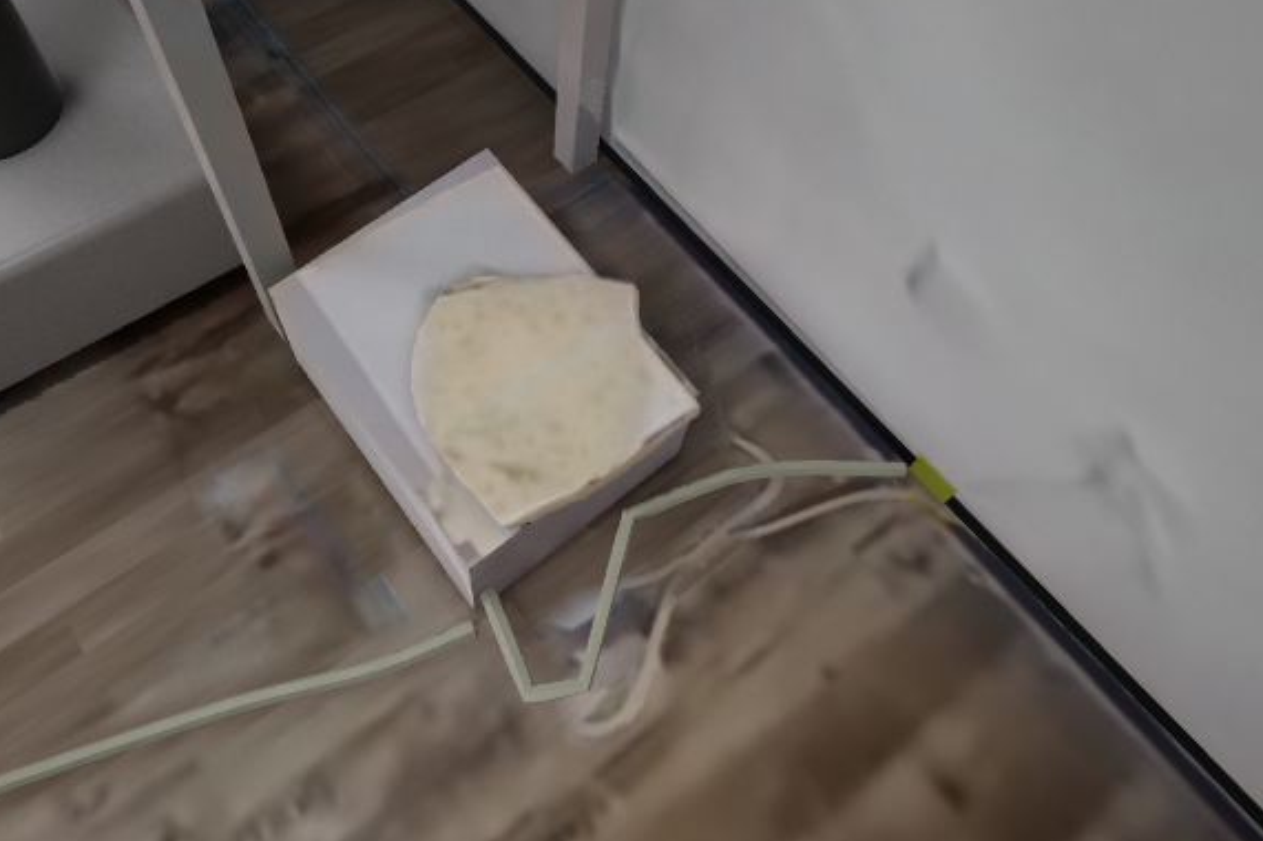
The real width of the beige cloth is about 28.3 centimetres.
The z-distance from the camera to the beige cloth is 110.9 centimetres.
